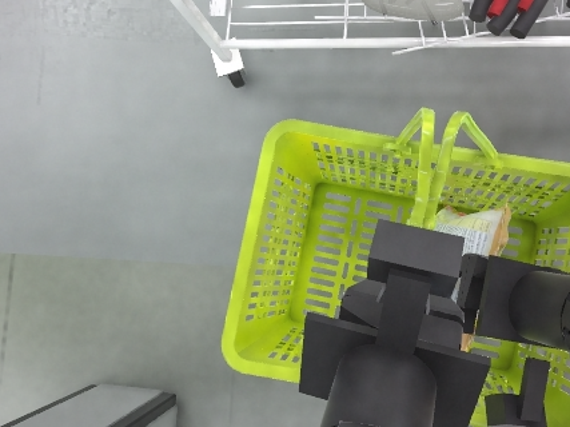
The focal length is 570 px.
The spot at (538, 62) vs the spot at (91, 91): is the first one nearer the camera?
A: Yes
B: No
-> A
Between the spot at (514, 306) and the snack rack at pixel (222, 58), which is nearer the lens?
A: the snack rack at pixel (222, 58)
B: the spot at (514, 306)
-> B
what is distance of the spot at (267, 380) to the camera
A: 32.6 in
B: 59.6 in
-> A
Checking: how far is the spot at (510, 178) from my camera right now?
A: 41.4 in
B: 21.6 in
-> B
Checking: how far is the spot at (289, 392) from my camera right now?
A: 32.2 in
B: 22.0 in
C: 47.2 in
D: 69.2 in
-> A
What's the z-distance of the spot at (264, 91) from the camera?
A: 34.5 in
B: 14.7 in
C: 22.5 in
D: 52.8 in
-> A
